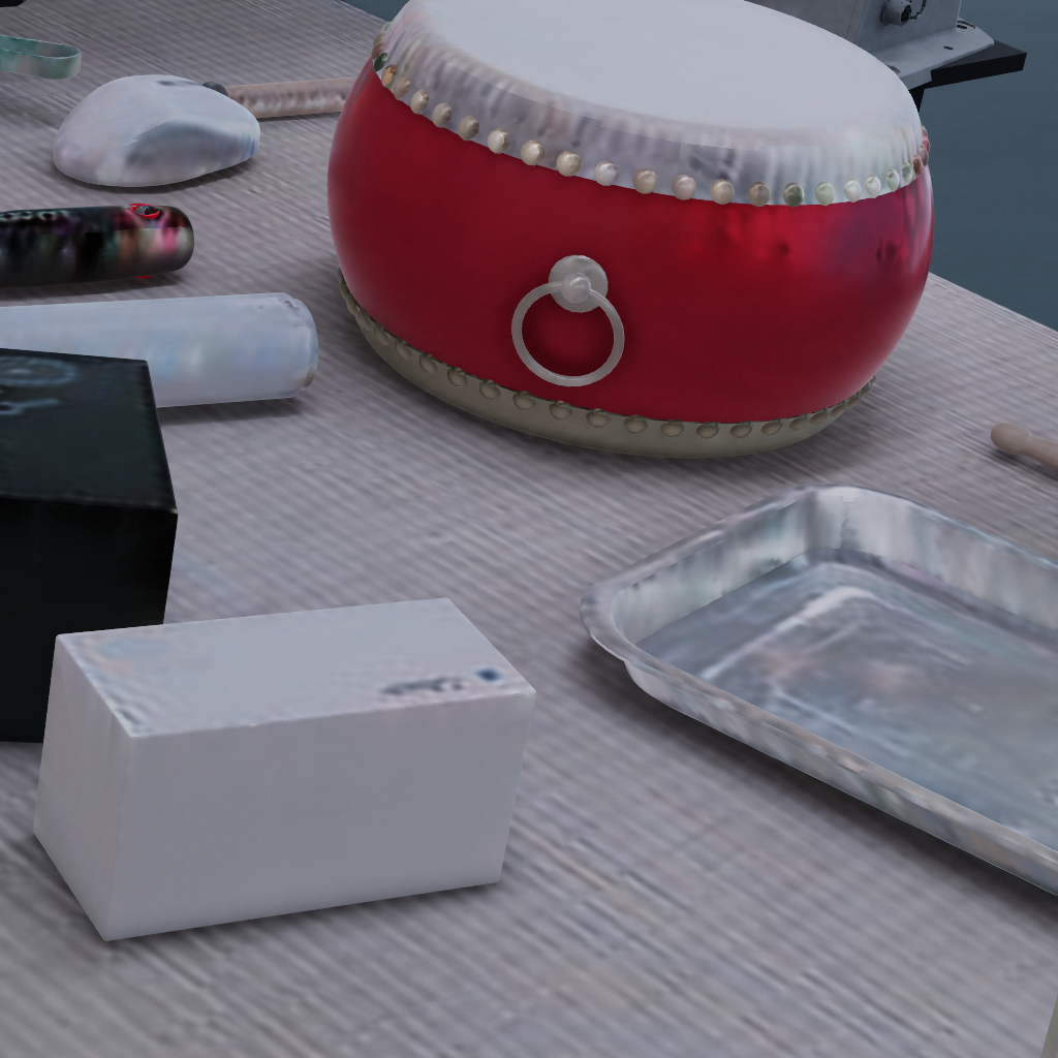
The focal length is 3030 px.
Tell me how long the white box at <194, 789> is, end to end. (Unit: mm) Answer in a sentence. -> Measured end to end, the white box at <194, 789> is approximately 134 mm.
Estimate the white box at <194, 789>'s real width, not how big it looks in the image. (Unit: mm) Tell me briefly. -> Edge to edge, the white box at <194, 789> spans 83 mm.
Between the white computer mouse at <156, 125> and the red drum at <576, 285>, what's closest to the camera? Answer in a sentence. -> For the white computer mouse at <156, 125> versus the red drum at <576, 285>, closer to the camera is the red drum.
